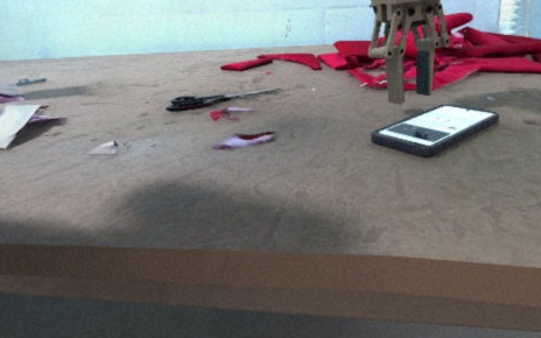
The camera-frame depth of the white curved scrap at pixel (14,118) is 22 inches.
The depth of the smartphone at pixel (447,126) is 17 inches.
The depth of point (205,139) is 20 inches.
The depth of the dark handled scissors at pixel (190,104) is 26 inches.
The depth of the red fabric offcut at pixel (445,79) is 27 inches.
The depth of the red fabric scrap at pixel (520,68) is 28 inches.
